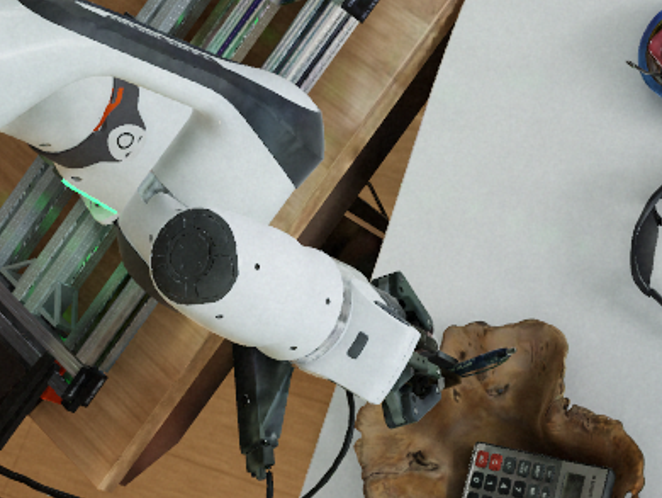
Operator: Give me the direct distance from the surface at 255,466 to the surface at 213,478.
Robot: 1.27 metres
Operator: how far is the surface at 598,56 from the surface at 43,143 in real life
Robot: 0.51 metres
Operator: I need the actual distance from the surface at 38,73 to the surface at 160,289, not the on-screen one.
Robot: 0.17 metres
Operator: From where this photo was taken, how far away is the surface at 598,56?
Robot: 1.74 metres
Operator: Between the surface at 213,478 and the surface at 403,400, which is further from where the shot was taken?
Robot: The surface at 213,478
Operator: Give the depth of the surface at 255,466 relative to the camera.
Robot: 1.50 metres
Operator: Of the two, the surface at 38,73 and the surface at 43,143, which one is farther back?
Robot: The surface at 43,143
